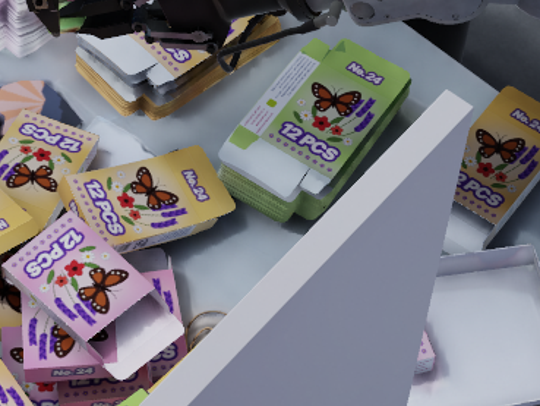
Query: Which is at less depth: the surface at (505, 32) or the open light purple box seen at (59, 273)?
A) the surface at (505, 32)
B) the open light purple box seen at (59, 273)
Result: B
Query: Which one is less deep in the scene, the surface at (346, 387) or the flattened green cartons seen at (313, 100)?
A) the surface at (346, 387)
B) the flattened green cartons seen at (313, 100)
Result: A
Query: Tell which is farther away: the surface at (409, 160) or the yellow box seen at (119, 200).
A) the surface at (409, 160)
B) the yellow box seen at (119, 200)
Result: B
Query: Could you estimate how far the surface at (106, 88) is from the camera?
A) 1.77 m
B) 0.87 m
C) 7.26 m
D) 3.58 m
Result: A
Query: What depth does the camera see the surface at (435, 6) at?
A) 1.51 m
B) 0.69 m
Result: A
